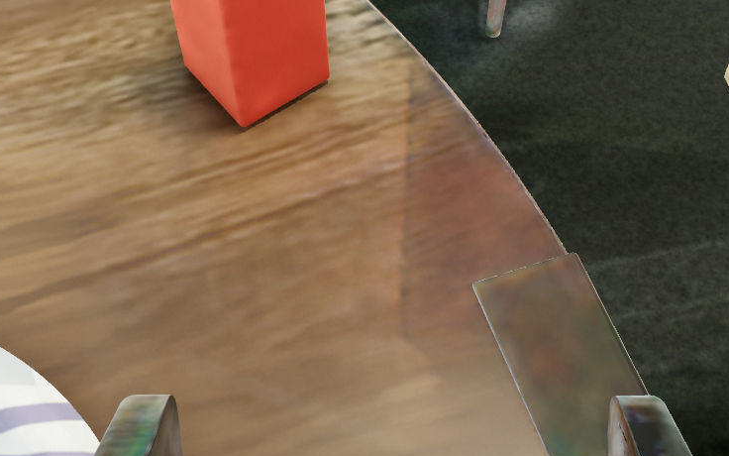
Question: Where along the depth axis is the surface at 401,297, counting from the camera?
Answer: 28.2 cm from the camera.

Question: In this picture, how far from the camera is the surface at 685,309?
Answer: It's roughly 149.6 cm from the lens.

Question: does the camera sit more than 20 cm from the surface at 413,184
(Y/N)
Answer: Y

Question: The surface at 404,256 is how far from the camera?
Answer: 28.9 cm.

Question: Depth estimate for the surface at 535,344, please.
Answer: Close to 27.3 cm.

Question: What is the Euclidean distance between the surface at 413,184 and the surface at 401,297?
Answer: I'd say 3.4 cm.

